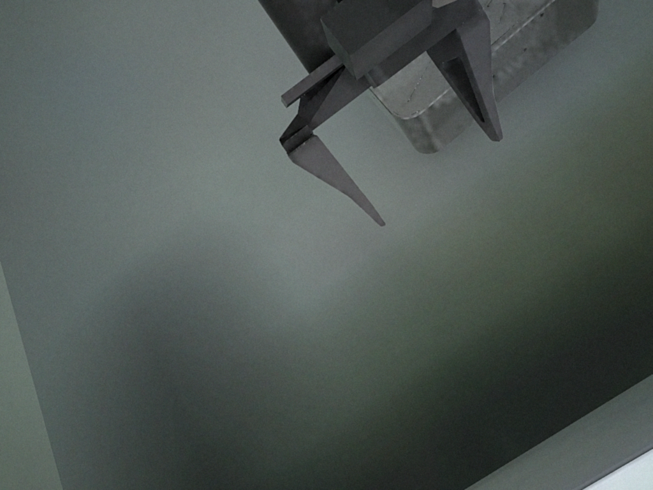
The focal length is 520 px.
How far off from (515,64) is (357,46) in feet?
3.291

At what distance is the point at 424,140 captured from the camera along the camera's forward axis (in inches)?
45.29

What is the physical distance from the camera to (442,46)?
0.319m

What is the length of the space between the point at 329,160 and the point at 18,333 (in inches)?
72.76

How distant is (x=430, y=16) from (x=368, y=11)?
3.1 cm

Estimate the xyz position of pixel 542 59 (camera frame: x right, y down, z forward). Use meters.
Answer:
(0.471, -0.406, 1.131)

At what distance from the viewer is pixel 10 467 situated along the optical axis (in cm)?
145.4

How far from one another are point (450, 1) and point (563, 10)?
0.225m

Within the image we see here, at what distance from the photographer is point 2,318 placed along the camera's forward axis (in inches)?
69.18

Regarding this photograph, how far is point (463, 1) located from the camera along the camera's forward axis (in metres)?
0.284

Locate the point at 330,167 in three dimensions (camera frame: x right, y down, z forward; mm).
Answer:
(2, -45, 299)

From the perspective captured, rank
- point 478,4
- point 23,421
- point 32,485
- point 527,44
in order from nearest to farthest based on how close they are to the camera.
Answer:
1. point 478,4
2. point 527,44
3. point 32,485
4. point 23,421

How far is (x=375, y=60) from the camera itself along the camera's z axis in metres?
0.233

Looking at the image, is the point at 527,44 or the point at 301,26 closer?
the point at 301,26

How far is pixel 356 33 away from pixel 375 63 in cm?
2.3

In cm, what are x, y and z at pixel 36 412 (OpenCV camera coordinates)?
(-91.5, 52.7, 163.2)

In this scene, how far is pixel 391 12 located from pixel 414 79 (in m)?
0.905

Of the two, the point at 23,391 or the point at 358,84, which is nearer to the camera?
the point at 358,84

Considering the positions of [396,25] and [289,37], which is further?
[289,37]

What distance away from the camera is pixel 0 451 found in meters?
1.462

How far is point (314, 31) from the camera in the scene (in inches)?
11.29

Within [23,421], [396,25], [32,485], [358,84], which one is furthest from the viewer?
[23,421]

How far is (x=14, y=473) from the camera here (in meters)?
1.453
